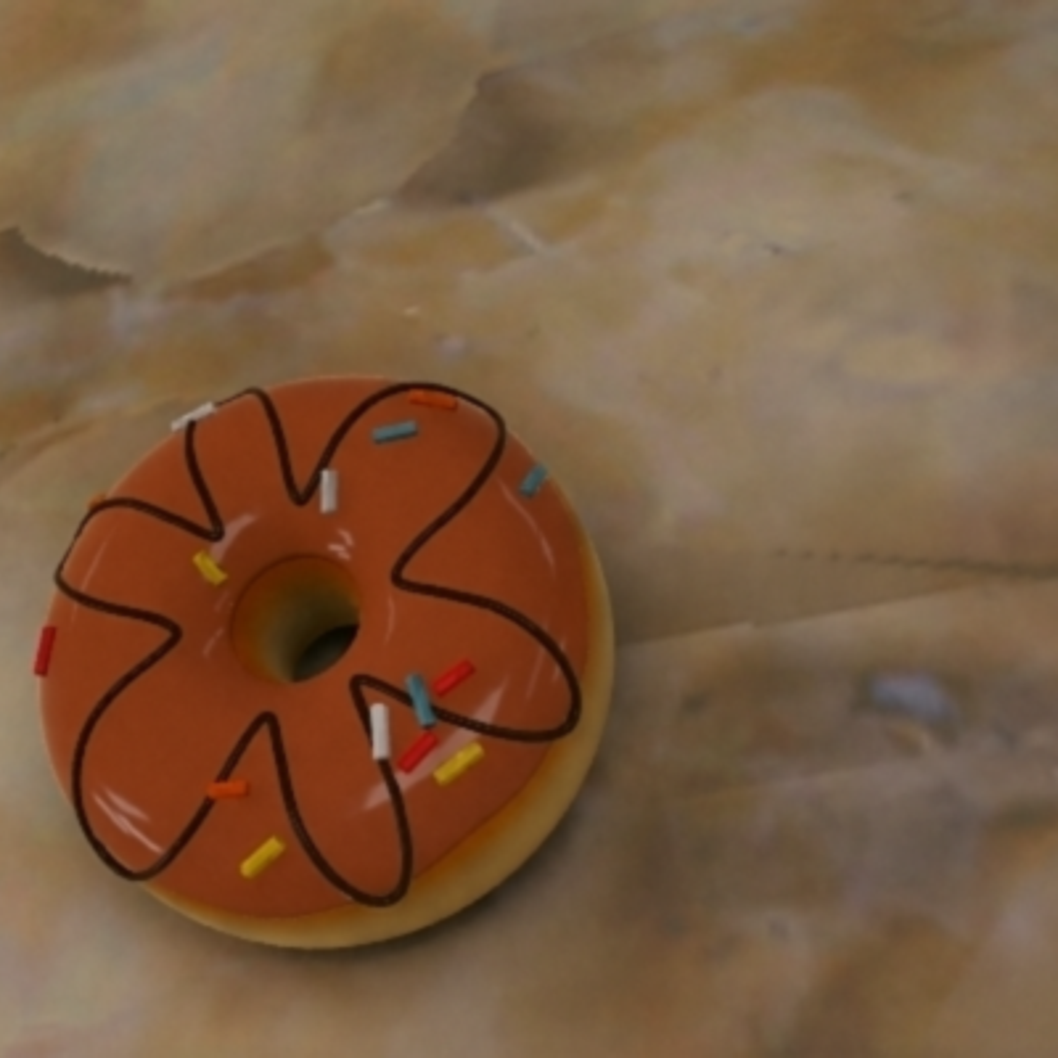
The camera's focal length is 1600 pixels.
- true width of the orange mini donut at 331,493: 0.05 m
